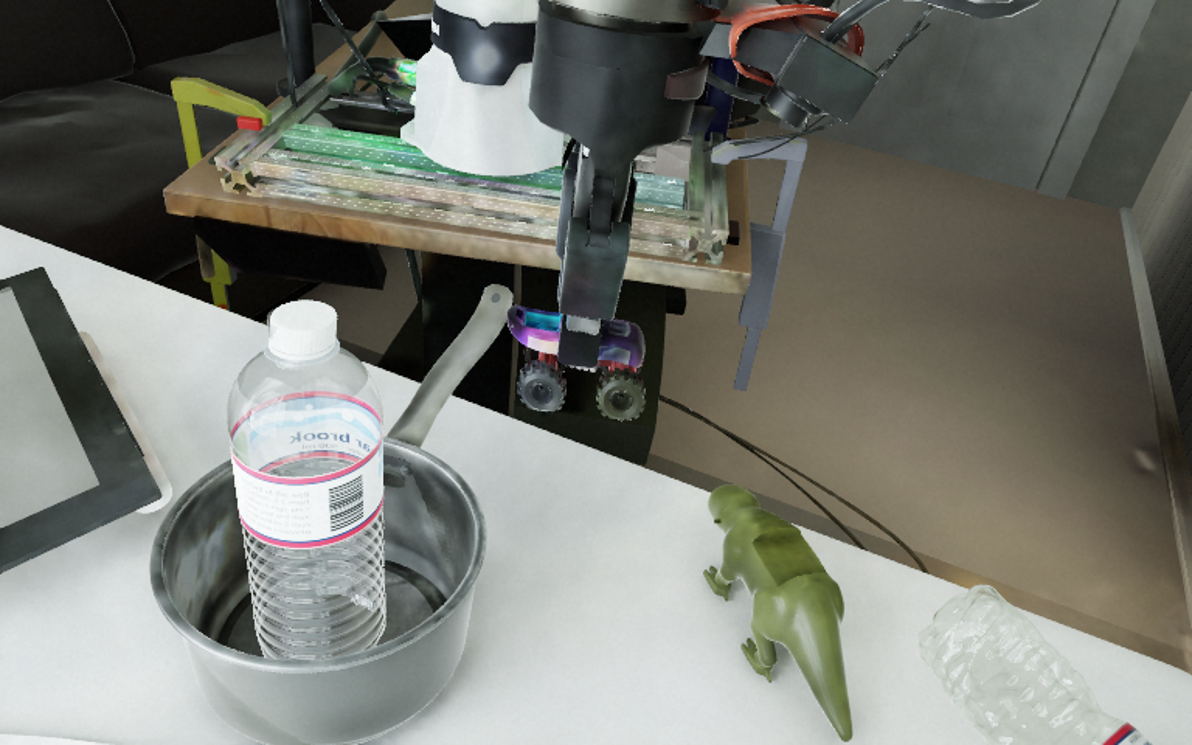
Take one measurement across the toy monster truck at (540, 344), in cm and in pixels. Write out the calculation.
Physical size ~ 5.7 cm
Edges: (535, 308), (550, 410)
Size in pixels = sqrt((550 - 535)**2 + (410 - 308)**2) = 103 px
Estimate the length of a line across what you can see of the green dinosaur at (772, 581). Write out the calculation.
Physical size ~ 15.6 cm
Edges: (723, 485), (852, 738)
Size in pixels = sqrt((852 - 723)**2 + (738 - 485)**2) = 284 px
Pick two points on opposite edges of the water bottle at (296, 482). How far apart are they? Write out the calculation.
Physical size ~ 6.1 cm
Edges: (236, 483), (383, 481)
Size in pixels = sqrt((383 - 236)**2 + (483 - 481)**2) = 147 px
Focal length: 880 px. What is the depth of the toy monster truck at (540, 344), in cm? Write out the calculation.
Distance from the camera = focal length * physical size / size in pixels = 880 * 5.7 / 103 = 48.7 cm
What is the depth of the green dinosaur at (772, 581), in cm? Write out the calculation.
Distance from the camera = focal length * physical size / size in pixels = 880 * 15.6 / 284 = 48.3 cm
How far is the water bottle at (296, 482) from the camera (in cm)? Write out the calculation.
Distance from the camera = focal length * physical size / size in pixels = 880 * 6.1 / 147 = 36.5 cm
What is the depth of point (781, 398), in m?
2.015
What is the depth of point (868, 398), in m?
2.057
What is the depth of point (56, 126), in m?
1.732
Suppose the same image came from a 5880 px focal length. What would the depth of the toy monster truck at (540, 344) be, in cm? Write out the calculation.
Distance from the camera = focal length * physical size / size in pixels = 5880 * 5.7 / 103 = 325.4 cm
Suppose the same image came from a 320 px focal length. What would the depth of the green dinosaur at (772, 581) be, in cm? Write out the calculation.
Distance from the camera = focal length * physical size / size in pixels = 320 * 15.6 / 284 = 17.6 cm
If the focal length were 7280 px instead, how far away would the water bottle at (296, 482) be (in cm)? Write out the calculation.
Distance from the camera = focal length * physical size / size in pixels = 7280 * 6.1 / 147 = 302.1 cm
